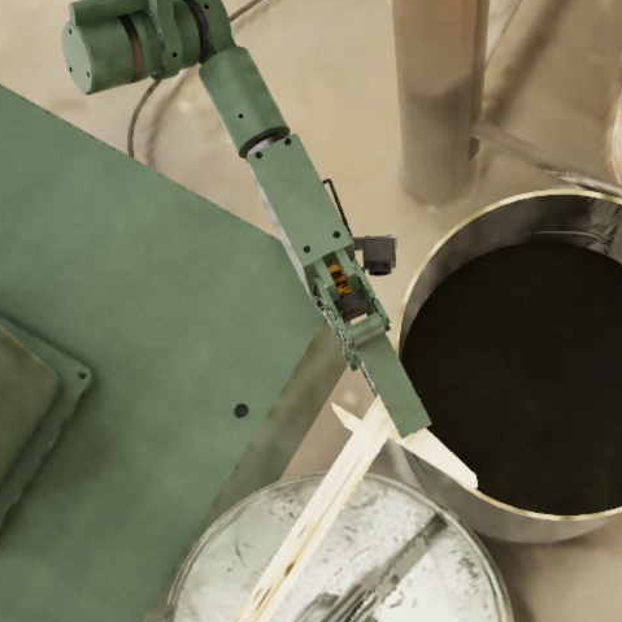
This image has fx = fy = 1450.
Estimate how far from the lens the surface at 538,247 is.
Options: 72.1 cm | 294.0 cm | 145.6 cm
145.6 cm
Kindly provide the distance between the surface at 435,543 and the surface at 135,449.
Options: 26.5 cm | 17.2 cm | 11.1 cm
26.5 cm
The surface at 538,247 from the surface at 426,568, distance?
Options: 42.8 cm | 21.0 cm
42.8 cm
Can you tell how far the surface at 426,568 is from the camera?
Options: 115.3 cm | 53.8 cm | 529.2 cm | 247.0 cm
115.3 cm
For this image, determine the depth of the surface at 33,230.
Options: 949.4 cm | 127.8 cm | 249.3 cm | 486.5 cm
127.8 cm
How much distance lies between the surface at 33,230 and the surface at 17,409, point to point?
Options: 19.2 cm | 6.9 cm | 4.1 cm | 11.5 cm
19.2 cm
How far into the scene is the surface at 17,409, counting from the camera?
Options: 115.7 cm | 54.1 cm | 25.3 cm
115.7 cm
From this vantage point, how far off is the surface at 435,543?
Options: 115.7 cm | 55.4 cm
115.7 cm
